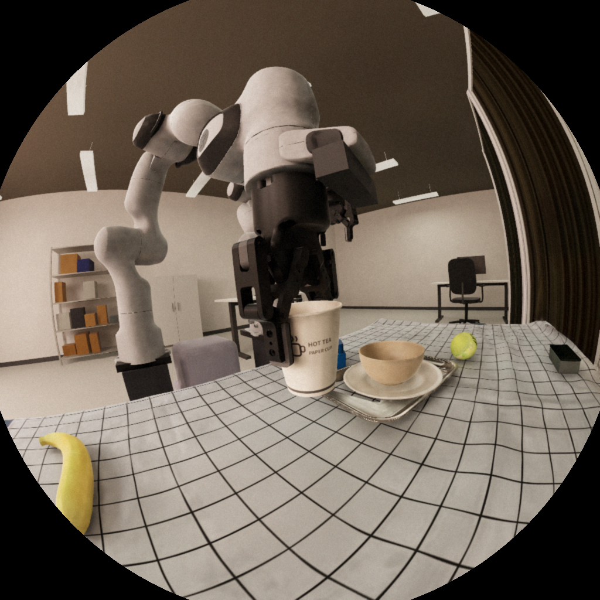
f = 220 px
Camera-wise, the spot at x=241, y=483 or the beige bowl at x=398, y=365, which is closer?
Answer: spot at x=241, y=483
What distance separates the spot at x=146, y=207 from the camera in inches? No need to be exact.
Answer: 18
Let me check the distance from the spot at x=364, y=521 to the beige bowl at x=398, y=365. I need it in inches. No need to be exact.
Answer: 9
